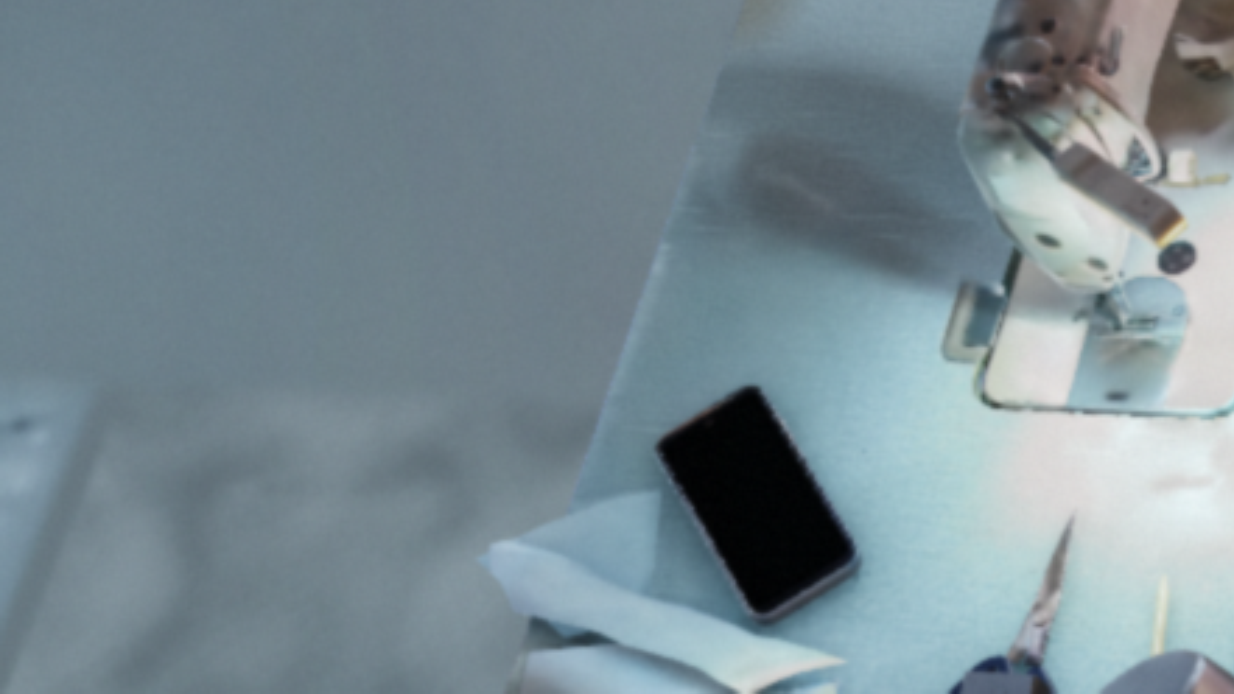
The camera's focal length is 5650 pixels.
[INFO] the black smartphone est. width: 0.08 metres
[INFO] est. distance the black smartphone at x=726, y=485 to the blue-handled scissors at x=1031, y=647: 0.25 metres
